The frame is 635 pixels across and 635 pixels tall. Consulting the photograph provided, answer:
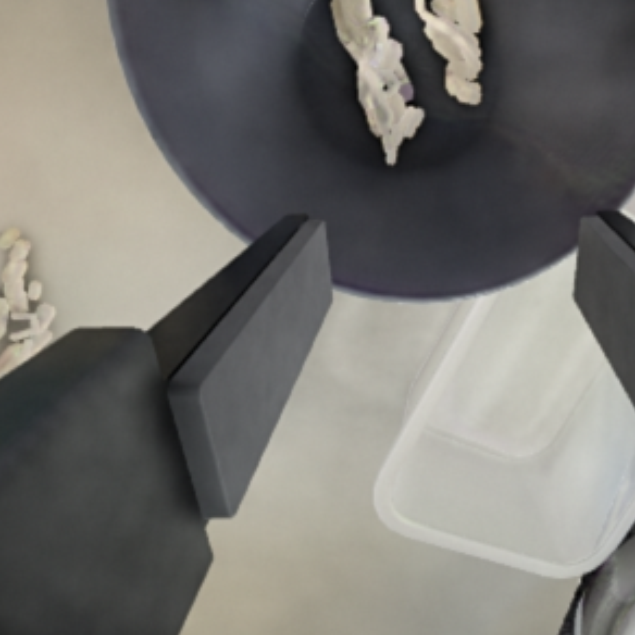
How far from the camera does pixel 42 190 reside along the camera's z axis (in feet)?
0.688

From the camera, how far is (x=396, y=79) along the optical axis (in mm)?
162

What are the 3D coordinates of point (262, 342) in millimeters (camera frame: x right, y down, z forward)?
(-4, 2, 61)

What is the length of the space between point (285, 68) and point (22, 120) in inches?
3.94

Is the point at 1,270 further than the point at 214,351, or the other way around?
the point at 1,270

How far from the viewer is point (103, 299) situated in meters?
0.227

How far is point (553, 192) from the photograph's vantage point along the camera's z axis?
13.5 cm

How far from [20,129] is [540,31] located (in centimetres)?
20.1

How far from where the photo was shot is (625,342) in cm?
5.6

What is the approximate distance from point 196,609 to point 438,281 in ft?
0.802

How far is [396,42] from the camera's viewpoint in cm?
15.8

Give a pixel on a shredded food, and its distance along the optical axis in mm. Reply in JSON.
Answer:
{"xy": [364, 25], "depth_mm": 157}

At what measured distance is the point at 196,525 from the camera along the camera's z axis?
0.055 m

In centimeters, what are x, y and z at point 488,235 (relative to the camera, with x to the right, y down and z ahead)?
(6.2, -3.0, 14.5)

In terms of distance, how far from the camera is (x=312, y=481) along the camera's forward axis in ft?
0.850

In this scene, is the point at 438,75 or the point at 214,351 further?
the point at 438,75

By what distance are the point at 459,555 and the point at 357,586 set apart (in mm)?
59

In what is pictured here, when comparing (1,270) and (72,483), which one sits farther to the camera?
(1,270)
